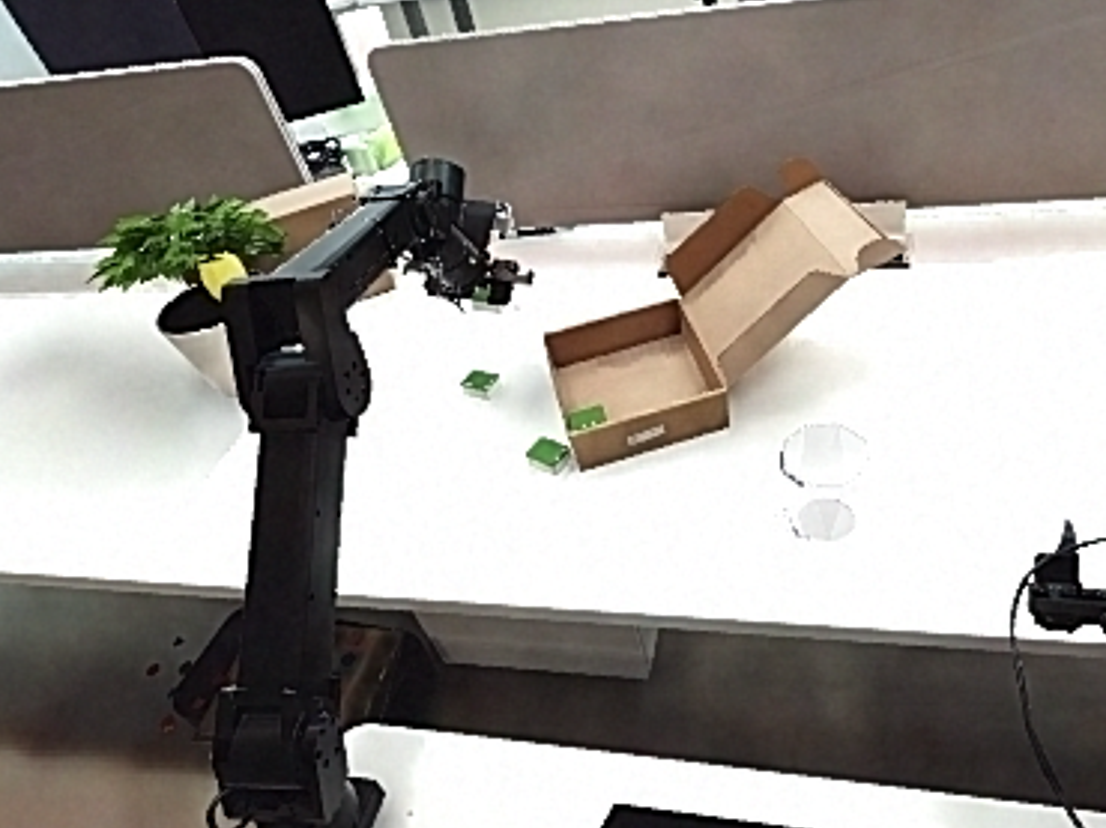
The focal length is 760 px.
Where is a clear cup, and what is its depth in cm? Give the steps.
Pixel: (838, 461)
Endpoints: (812, 540), (832, 425)
Apparent size = √((832 − 812)² + (540 − 425)²) = 117 px
True size ≈ 11.3 cm
Distance from the camera = focal length × true size / apparent size = 760 × 11.3 / 117 = 73.4 cm
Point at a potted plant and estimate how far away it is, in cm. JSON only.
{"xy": [141, 255], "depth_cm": 93.5}
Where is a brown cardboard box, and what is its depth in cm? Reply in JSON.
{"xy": [781, 246], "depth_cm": 91.6}
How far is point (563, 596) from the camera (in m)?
0.752
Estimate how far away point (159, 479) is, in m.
0.975
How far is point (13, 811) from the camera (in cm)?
144.7
